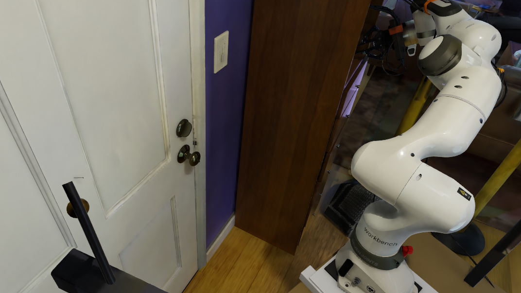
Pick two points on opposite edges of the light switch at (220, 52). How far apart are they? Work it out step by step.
True size ≈ 12.3 cm
Edge pixels: (220, 69), (221, 33)
Size in the image = √((221 − 220)² + (69 − 33)²) = 36 px
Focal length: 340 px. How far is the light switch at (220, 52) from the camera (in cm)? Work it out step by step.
Depth = focal length × true size ÷ size in the image = 340 × 12.3 ÷ 36 = 116.2 cm
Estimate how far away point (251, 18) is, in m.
1.264
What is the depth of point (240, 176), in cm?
176.4
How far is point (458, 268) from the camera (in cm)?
102.7
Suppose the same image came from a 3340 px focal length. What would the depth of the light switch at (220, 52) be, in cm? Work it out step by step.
Depth = focal length × true size ÷ size in the image = 3340 × 12.3 ÷ 36 = 1141.2 cm
